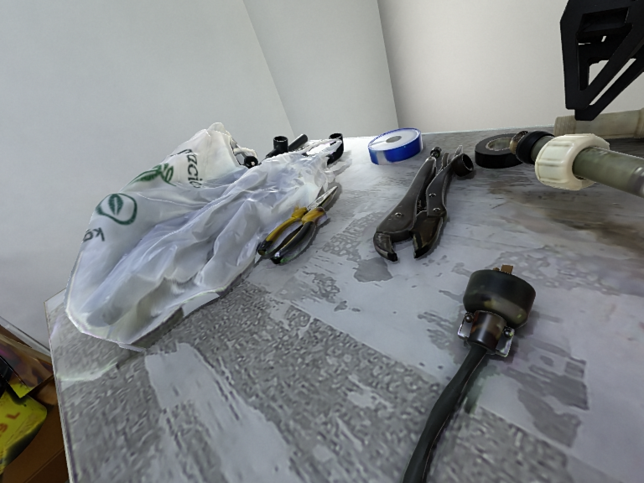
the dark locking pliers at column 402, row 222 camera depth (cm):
29.7
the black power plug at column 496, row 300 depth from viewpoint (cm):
17.2
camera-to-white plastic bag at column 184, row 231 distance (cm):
33.1
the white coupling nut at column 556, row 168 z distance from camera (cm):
20.6
